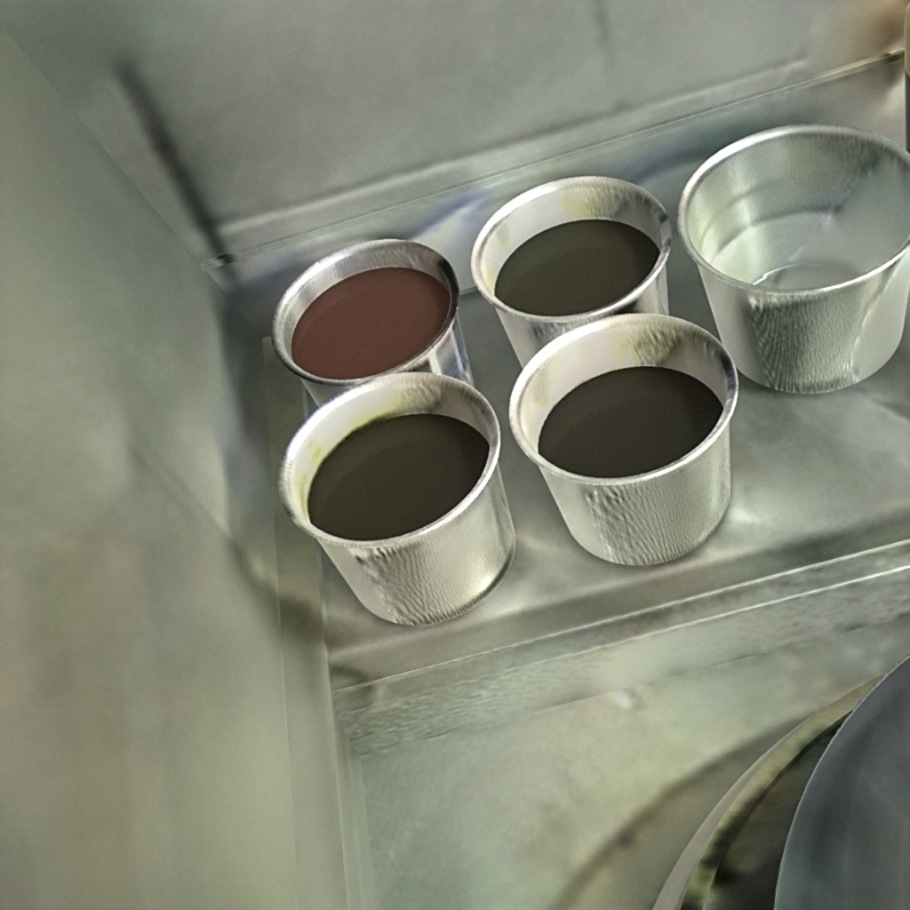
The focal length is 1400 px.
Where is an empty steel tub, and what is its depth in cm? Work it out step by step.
Pixel: (817, 196)
Edges: (793, 124), (793, 392)
Apparent span = 392 - 124 = 268 px
Physical span ≈ 20.6 cm
Distance from the camera = focal length · physical span / apparent span = 1400 · 20.6 / 268 = 107.6 cm
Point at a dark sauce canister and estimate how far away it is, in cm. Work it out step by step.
Pixel: (362, 465)
Edges: (335, 396), (496, 588)
Apparent span = √((496 - 335)² + (588 - 396)²) = 251 px
Physical span ≈ 18.1 cm
Distance from the camera = focal length · physical span / apparent span = 1400 · 18.1 / 251 = 101.0 cm
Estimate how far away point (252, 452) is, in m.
1.112
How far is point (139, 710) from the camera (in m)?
0.800
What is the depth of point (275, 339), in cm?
109.0
